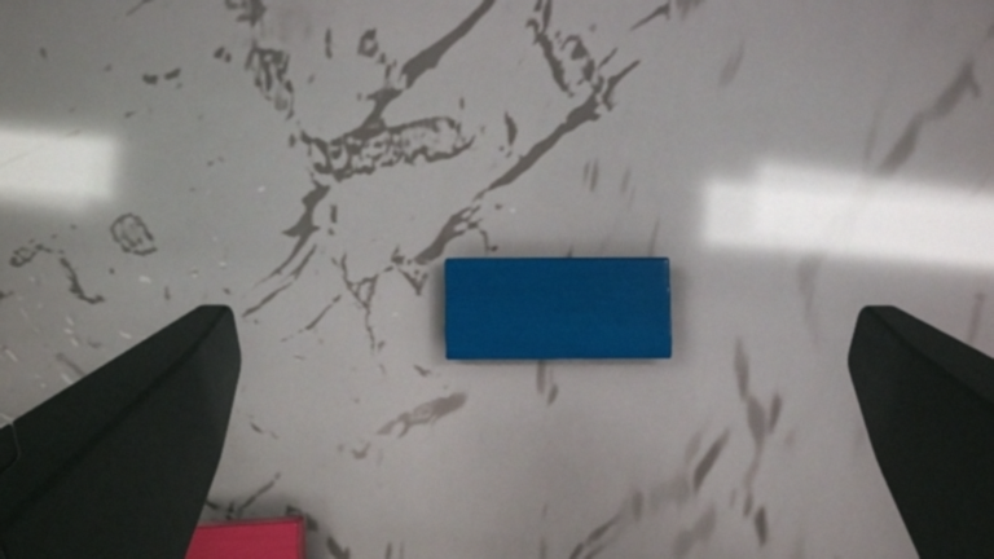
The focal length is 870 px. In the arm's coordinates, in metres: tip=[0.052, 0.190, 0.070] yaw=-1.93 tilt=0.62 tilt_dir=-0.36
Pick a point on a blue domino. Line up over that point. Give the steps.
Blue domino: pixel (479, 302)
Where the gripper would land: (532, 340)
Offset right in the picture ≈ -0.010 m
Offset up in the picture ≈ 0.007 m
Picture right, in the arm's axes = (cos(yaw), sin(yaw)) = (cos(-1.93), sin(-1.93)) = (-0.352, -0.936)
Picture up, in the arm's axes = (-sin(yaw), cos(yaw)) = (0.936, -0.352)
Move = offset right × picture right + offset up × picture up = -0.010 × (-0.352, -0.936) + 0.007 × (0.936, -0.352) = (0.010, 0.007) m
New position = tip + move = (0.052, 0.190) + (0.010, 0.007) = (0.062, 0.197) m
Length of the move = √(0.010² + 0.007²) = 0.012 m
Lined up before the move (within 0.02 m)? 0.012 < 0.02, so yes
